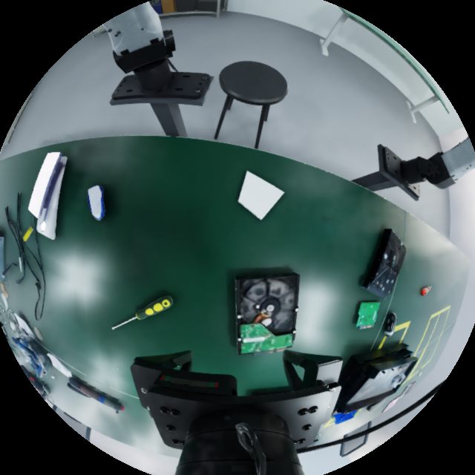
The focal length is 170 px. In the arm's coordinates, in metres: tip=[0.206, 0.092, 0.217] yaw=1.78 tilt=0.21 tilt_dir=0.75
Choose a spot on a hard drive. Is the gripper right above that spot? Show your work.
Hard drive: pixel (280, 292)
Where the gripper would land: (230, 311)
Error right in the picture ~ 0.077 m
Error up in the picture ~ 0.038 m
Picture right, in the arm's axes = (cos(yaw), sin(yaw)) = (cos(1.78), sin(1.78)) = (-0.208, 0.978)
Picture up, in the arm's axes = (-sin(yaw), cos(yaw)) = (-0.978, -0.208)
Move = error right * picture right + error up * picture up = 0.077 * (-0.208, 0.978) + 0.038 * (-0.978, -0.208) = (-0.053, 0.067) m
New position = tip + move = (0.206, 0.092) + (-0.053, 0.067) = (0.153, 0.159) m
Length of the move = sqrt((-0.053)**2 + 0.067**2) = 0.085 m
Lined up (within 0.02 m)? 0.085 >= 0.02, so no
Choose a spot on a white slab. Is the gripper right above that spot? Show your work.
White slab: pixel (263, 199)
Where the gripper would land: (230, 311)
Error right in the picture ~ 0.052 m
Error up in the picture ~ 0.183 m
Picture right, in the arm's axes = (cos(yaw), sin(yaw)) = (cos(1.78), sin(1.78)) = (-0.208, 0.978)
Picture up, in the arm's axes = (-sin(yaw), cos(yaw)) = (-0.978, -0.208)
Move = error right * picture right + error up * picture up = 0.052 * (-0.208, 0.978) + 0.183 * (-0.978, -0.208) = (-0.190, 0.013) m
New position = tip + move = (0.206, 0.092) + (-0.190, 0.013) = (0.016, 0.105) m
Length of the move = sqrt((-0.190)**2 + 0.013**2) = 0.190 m
Lined up (within 0.02 m)? 0.190 >= 0.02, so no
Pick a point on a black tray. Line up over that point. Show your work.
Black tray: pixel (374, 371)
Where the gripper would land: (230, 311)
Error right in the picture ~ 0.319 m
Error up in the picture ~ -0.183 m
Picture right, in the arm's axes = (cos(yaw), sin(yaw)) = (cos(1.78), sin(1.78)) = (-0.208, 0.978)
Picture up, in the arm's axes = (-sin(yaw), cos(yaw)) = (-0.978, -0.208)
Move = error right * picture right + error up * picture up = 0.319 * (-0.208, 0.978) + (-0.183) * (-0.978, -0.208) = (0.113, 0.350) m
New position = tip + move = (0.206, 0.092) + (0.113, 0.350) = (0.319, 0.442) m
Length of the move = sqrt(0.113**2 + 0.350**2) = 0.368 m
Already lined up (within 0.02 m)? 0.368 >= 0.02, so no
